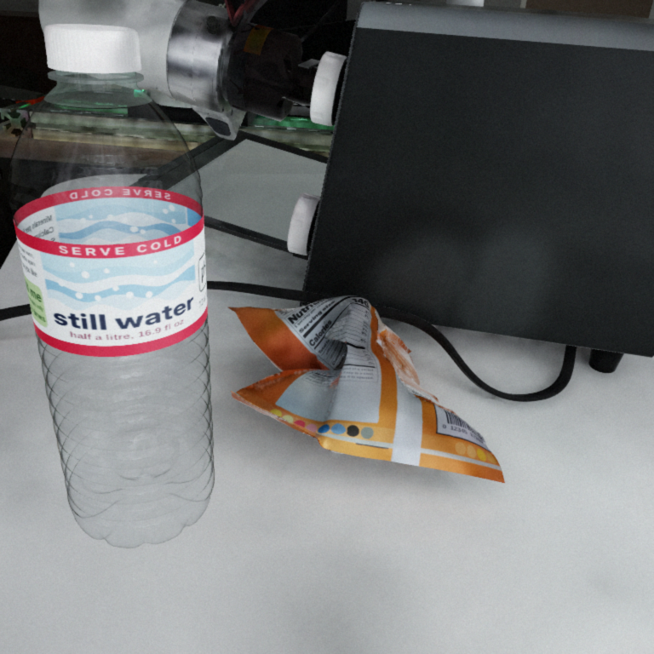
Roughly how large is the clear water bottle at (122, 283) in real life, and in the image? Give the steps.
Physical size ≈ 17.6 cm
Edges: (81, 72), (173, 538)
Size in the image = √((173 − 81)² + (538 − 72)²) = 475 px
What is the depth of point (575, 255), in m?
0.35
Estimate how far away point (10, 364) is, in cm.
36.8
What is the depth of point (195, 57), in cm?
52.2
